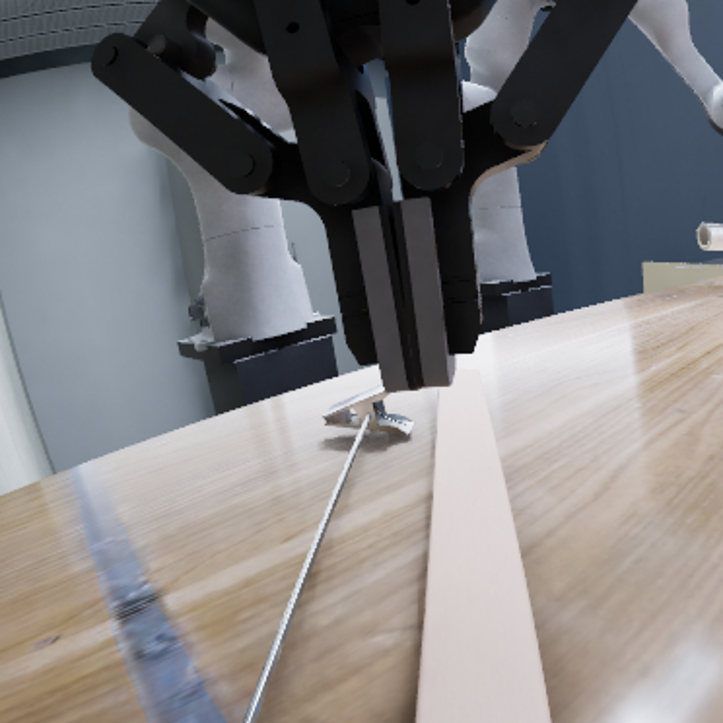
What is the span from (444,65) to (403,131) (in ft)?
0.048

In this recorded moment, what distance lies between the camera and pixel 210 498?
0.239 m

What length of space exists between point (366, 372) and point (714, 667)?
37.0cm

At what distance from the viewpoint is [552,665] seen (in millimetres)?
105

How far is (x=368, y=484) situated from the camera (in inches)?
8.92

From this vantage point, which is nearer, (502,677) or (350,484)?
(502,677)

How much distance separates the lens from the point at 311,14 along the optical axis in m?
0.082

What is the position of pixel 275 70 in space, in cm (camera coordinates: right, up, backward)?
(-1.6, 5.4, -8.6)

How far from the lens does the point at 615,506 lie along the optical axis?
0.172 m

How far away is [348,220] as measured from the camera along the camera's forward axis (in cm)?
10.0

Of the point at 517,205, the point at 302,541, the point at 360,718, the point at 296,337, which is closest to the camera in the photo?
the point at 360,718

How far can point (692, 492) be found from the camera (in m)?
0.169

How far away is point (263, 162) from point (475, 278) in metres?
0.047

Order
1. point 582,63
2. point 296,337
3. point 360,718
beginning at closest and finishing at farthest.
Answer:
point 582,63, point 360,718, point 296,337

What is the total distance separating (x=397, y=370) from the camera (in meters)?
0.101

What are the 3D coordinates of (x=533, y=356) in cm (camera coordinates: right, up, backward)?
(14.1, 0.7, -41.4)

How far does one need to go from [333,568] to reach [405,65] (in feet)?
0.489

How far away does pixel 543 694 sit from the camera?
85 mm

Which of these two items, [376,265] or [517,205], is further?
[517,205]

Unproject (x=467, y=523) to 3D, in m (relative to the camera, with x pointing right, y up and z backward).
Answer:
(0.033, -0.050, -0.154)

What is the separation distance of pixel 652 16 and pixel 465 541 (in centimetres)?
94.6

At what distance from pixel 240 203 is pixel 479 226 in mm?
471
